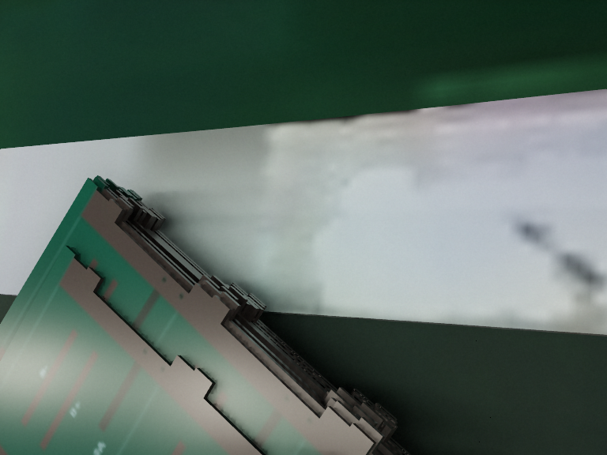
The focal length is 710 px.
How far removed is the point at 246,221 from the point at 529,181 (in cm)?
6.1

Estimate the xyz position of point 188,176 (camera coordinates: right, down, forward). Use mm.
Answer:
(-27, -12, 169)

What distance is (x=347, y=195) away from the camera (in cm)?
14.5

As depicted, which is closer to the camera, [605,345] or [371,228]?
[605,345]

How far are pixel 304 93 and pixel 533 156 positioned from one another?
0.194 ft

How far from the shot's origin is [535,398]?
0.396 ft

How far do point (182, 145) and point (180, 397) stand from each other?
6.8 cm

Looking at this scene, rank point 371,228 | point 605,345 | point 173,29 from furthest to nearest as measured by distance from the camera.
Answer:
point 173,29, point 371,228, point 605,345

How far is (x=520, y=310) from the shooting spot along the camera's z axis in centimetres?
12.2

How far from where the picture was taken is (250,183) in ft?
0.522

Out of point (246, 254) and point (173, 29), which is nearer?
point (246, 254)

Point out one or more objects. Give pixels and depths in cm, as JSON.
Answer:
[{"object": "panel", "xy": [285, 377], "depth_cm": 12.2}]

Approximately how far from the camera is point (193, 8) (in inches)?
7.57

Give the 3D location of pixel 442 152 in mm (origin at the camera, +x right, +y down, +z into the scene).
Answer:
(27, -14, 136)

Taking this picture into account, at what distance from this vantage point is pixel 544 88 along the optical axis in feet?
0.447

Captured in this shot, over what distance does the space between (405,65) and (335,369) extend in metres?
0.066

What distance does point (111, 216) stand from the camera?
0.148m

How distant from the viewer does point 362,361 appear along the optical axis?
0.455 feet
